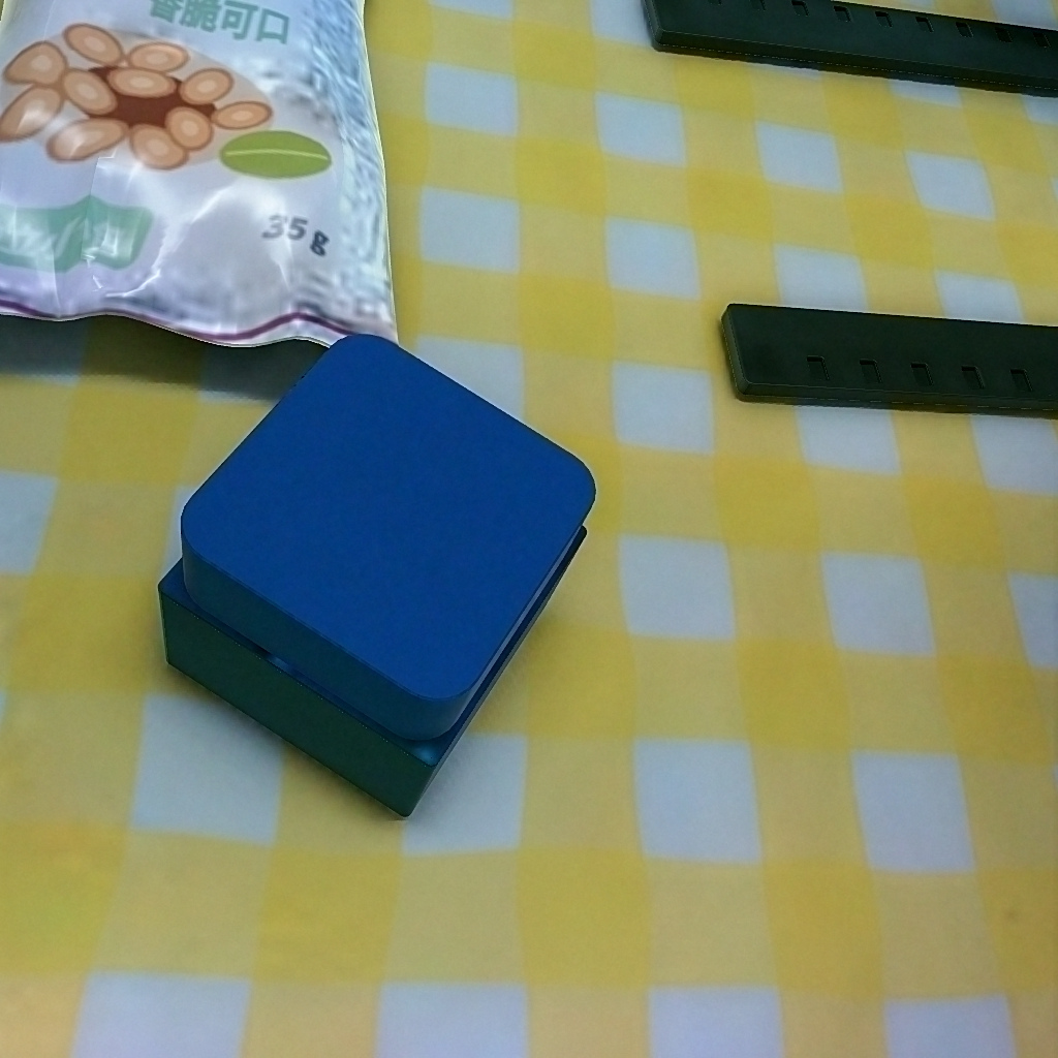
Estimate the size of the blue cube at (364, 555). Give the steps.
Actual span ~ 8.1 cm
Edge pixels: (257, 722), (471, 391)
Span in pixels = sqrt((471 - 257)**2 + (722 - 391)**2) = 394 px
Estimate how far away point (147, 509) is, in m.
0.263
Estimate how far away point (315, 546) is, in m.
0.201
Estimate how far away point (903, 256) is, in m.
0.364
